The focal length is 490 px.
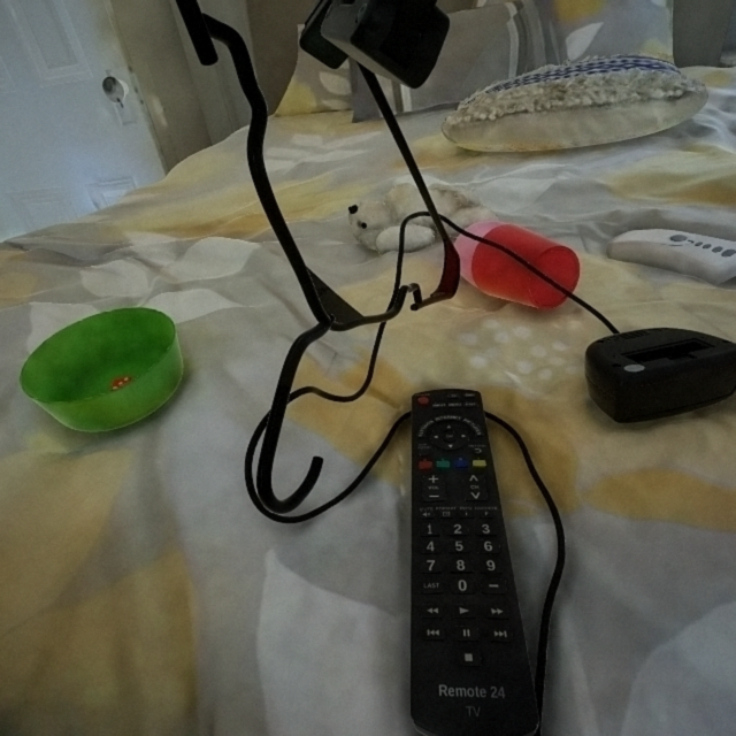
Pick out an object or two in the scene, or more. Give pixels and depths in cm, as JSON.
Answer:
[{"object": "white remote", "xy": [657, 251], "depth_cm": 53.0}, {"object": "black tv remote", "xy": [467, 634], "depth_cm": 21.3}, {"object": "green round dish", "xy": [67, 392], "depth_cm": 42.6}, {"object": "black cable", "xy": [561, 550], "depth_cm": 25.2}]

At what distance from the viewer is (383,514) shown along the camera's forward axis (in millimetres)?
296

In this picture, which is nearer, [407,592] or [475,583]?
[475,583]

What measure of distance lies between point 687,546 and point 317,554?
197 mm

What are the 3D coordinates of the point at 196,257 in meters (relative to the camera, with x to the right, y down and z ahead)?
(-0.225, -0.145, 0.642)

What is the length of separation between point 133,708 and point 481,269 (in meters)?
0.431

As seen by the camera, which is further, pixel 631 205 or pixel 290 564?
pixel 631 205

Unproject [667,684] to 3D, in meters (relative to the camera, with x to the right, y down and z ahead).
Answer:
(0.123, 0.130, 0.201)

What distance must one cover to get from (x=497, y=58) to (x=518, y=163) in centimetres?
66.1

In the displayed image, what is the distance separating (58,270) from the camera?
0.669m

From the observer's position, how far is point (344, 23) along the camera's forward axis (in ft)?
0.535

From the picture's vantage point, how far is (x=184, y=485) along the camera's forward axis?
1.041ft

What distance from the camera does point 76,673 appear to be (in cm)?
23.7

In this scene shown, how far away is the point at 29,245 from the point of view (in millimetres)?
780

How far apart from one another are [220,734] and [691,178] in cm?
81.9

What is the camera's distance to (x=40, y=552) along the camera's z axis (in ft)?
0.986

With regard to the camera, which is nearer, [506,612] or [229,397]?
[506,612]

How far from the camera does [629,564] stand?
253 mm
